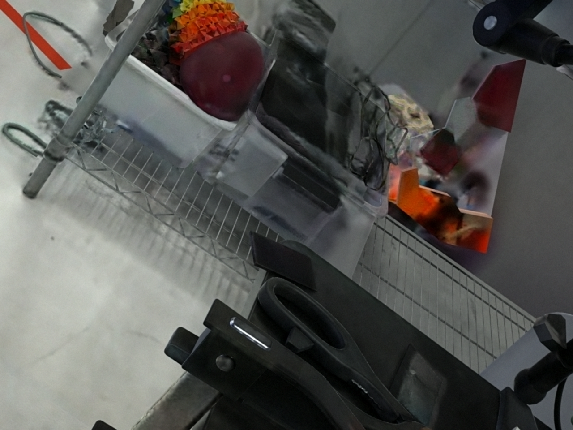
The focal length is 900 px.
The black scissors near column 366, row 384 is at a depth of 44 centimetres.
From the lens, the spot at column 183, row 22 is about 160 centimetres away.
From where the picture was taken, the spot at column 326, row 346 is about 44 centimetres away.
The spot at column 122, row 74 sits 149 centimetres from the camera.
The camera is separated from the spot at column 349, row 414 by 36 centimetres.
